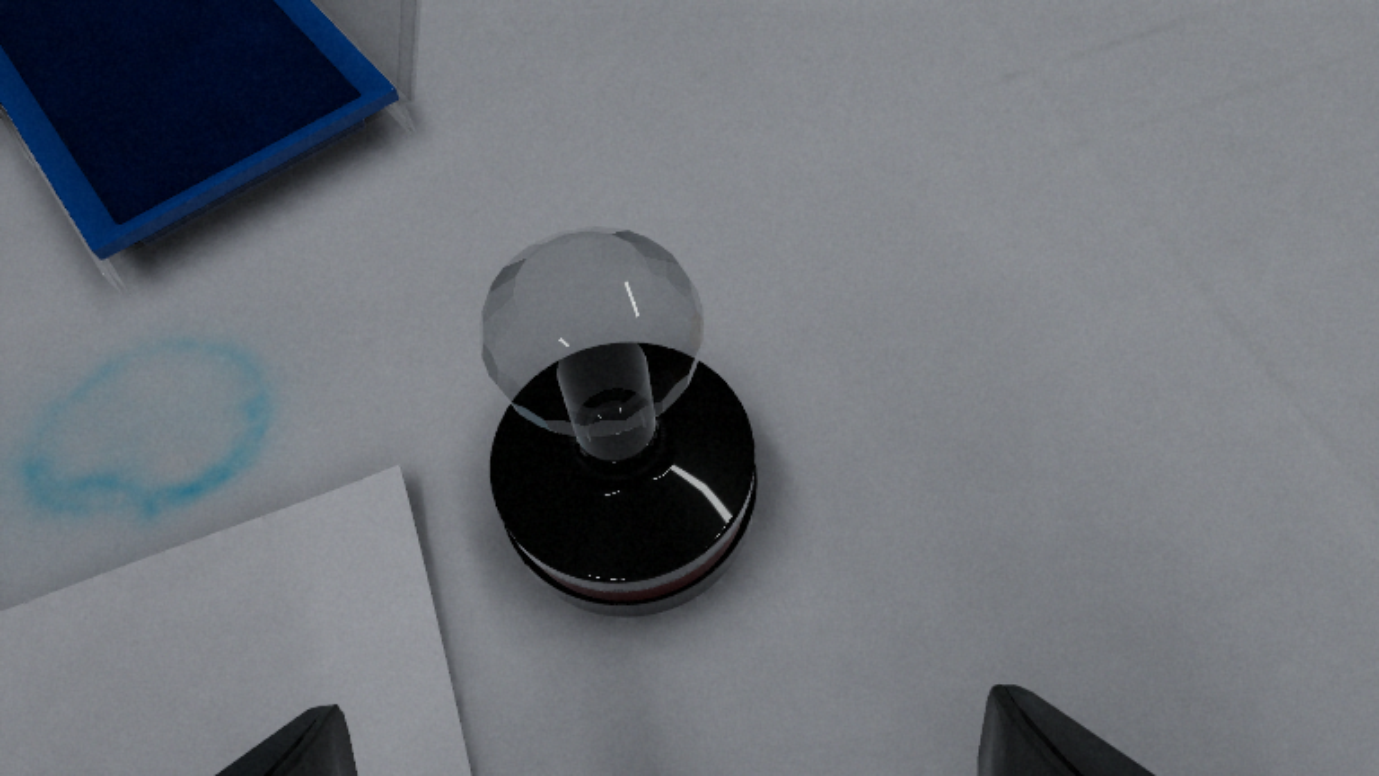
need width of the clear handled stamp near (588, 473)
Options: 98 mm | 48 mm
48 mm
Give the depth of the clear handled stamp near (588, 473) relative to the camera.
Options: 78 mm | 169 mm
169 mm
